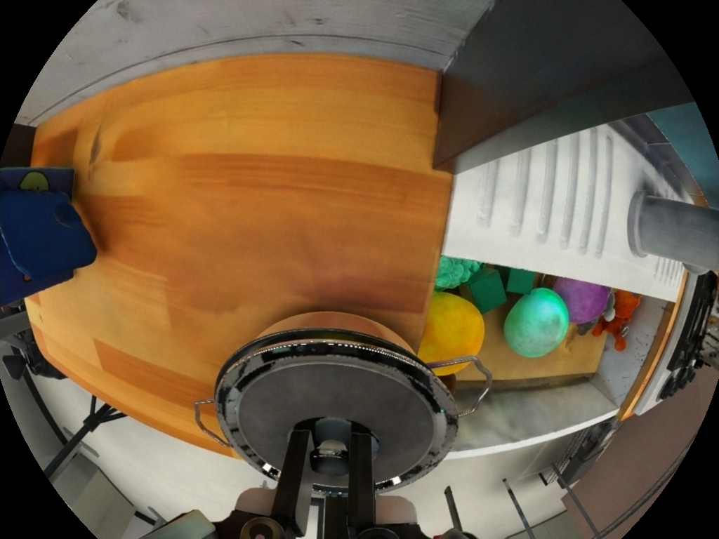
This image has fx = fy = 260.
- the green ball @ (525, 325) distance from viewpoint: 182mm
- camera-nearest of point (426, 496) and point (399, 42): Point (399, 42)
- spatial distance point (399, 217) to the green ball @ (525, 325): 160mm
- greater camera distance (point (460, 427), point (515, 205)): Point (460, 427)
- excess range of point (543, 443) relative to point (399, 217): 883mm
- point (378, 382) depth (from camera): 79mm
